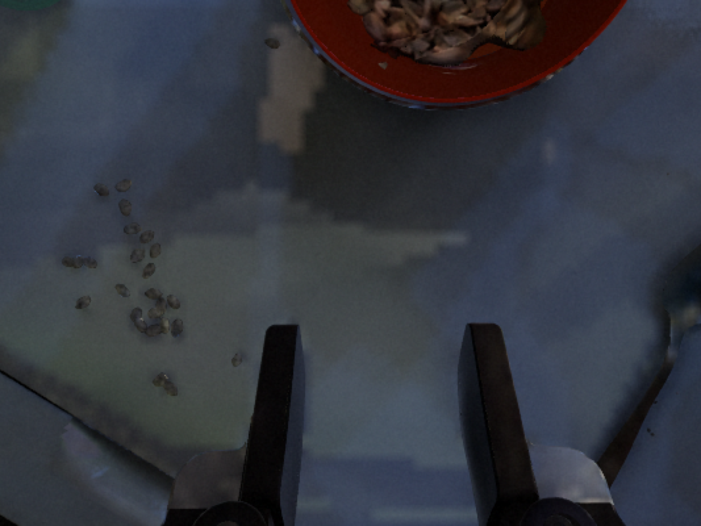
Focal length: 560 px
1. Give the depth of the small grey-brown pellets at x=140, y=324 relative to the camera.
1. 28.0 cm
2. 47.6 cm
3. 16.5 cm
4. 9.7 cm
1
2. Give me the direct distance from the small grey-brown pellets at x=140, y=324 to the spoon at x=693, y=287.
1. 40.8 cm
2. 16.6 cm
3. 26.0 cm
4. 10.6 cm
3
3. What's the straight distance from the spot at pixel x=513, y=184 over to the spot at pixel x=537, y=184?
1.0 cm.
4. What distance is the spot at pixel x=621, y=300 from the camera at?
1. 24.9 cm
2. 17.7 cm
1
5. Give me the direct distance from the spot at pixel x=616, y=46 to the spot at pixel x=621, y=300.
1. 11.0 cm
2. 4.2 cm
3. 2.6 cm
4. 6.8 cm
1
